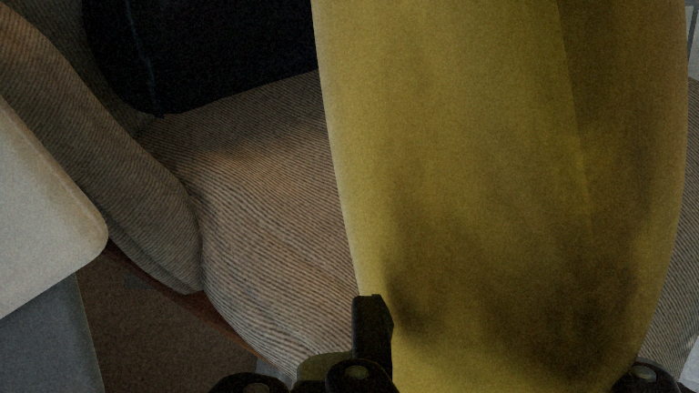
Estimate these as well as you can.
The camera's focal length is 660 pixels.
From where this photo was taken, how far away is the spot at (x=672, y=224)? Answer in cm. Answer: Roughly 10.2 centimeters.
Say the depth of the spot at (x=442, y=254). Answer in cm. Answer: 13.0 centimeters, roughly.
Need to know the nearer one: the spot at (x=204, y=161) or the spot at (x=72, y=125). Answer: Looks like the spot at (x=72, y=125).
How much distance separates the camera from the spot at (x=376, y=85)? Answer in cm. Answer: It's about 13.3 centimeters away.
What is the distance between the camera and the spot at (x=500, y=164)? Answer in cm. Answer: That's 8.6 centimeters.
Quick check: how far is the spot at (x=442, y=254) from the spot at (x=204, y=161)? Answer in cm. Answer: Approximately 64.9 centimeters.
